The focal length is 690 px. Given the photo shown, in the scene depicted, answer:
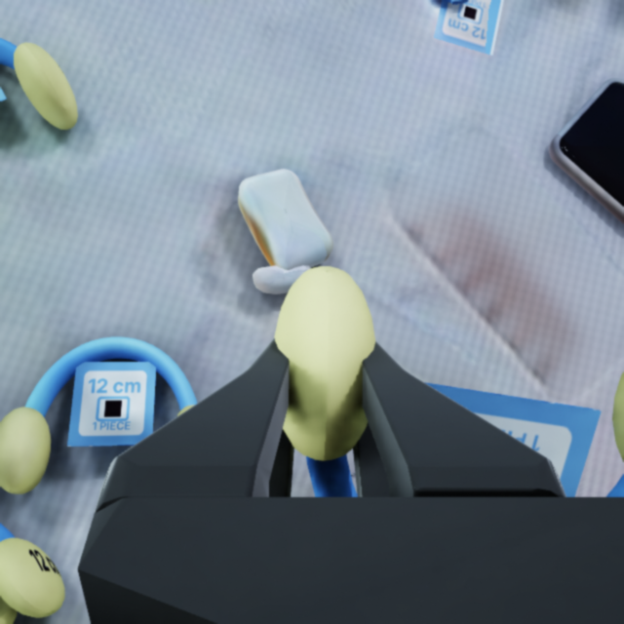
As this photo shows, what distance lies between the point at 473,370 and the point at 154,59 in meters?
0.273

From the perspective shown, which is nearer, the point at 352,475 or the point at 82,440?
the point at 82,440

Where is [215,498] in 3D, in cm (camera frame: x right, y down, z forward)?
(-1.2, 2.2, 8.3)

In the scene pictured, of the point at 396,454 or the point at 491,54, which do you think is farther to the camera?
the point at 491,54

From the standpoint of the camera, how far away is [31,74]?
0.365 m

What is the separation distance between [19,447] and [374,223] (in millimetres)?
234

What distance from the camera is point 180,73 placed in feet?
1.408

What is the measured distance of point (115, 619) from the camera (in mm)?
81

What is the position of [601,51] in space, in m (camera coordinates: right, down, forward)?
(0.198, -0.179, 0.474)

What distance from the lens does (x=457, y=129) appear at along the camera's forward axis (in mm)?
446

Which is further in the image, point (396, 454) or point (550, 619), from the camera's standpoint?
point (396, 454)

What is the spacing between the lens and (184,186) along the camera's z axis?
414 millimetres

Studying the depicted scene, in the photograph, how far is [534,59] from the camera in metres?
0.465

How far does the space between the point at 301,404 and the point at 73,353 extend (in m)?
0.263

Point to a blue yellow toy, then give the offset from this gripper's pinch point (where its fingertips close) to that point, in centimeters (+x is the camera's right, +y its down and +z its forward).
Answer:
(110,408), offset (-10.7, 4.1, 19.6)

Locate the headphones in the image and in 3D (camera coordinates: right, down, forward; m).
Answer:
(31, 66), at (-0.147, -0.129, 0.363)

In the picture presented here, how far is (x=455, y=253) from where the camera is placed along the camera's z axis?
428 millimetres

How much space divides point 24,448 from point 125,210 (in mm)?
150

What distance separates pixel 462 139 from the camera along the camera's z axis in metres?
0.445
